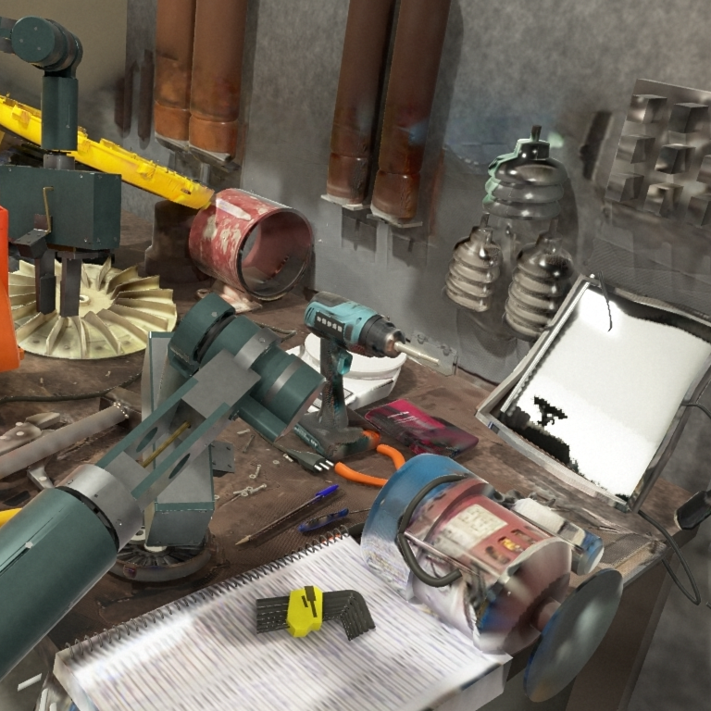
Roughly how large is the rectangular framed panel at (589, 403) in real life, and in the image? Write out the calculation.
True size ~ 22.5 cm
Edges: (549, 472), (651, 298)
Size in the image = sqrt((651 - 549)**2 + (472 - 298)**2) = 202 px
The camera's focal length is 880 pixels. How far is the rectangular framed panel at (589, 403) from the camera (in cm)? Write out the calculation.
Depth = focal length * true size / size in the image = 880 * 22.5 / 202 = 98.0 cm
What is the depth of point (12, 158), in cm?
139.5
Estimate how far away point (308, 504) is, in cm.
90.3
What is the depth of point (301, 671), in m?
0.67
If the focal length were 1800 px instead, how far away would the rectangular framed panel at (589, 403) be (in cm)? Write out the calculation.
Depth = focal length * true size / size in the image = 1800 * 22.5 / 202 = 200.5 cm
